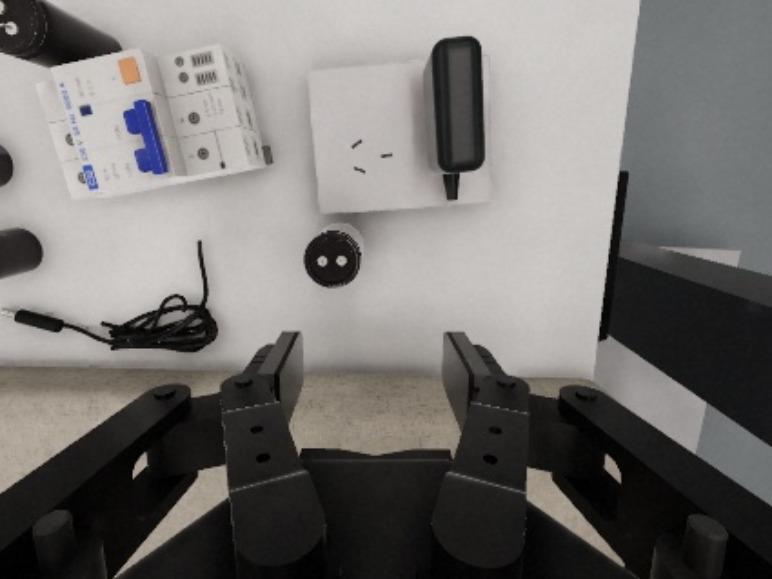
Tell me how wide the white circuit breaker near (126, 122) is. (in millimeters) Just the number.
68
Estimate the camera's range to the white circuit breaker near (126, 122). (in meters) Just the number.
0.193
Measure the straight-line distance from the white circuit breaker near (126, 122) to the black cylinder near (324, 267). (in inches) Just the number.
4.6
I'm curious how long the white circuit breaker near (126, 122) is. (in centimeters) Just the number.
10.5
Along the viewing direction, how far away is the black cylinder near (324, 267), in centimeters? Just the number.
21.5
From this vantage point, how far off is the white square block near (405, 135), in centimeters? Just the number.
22.4
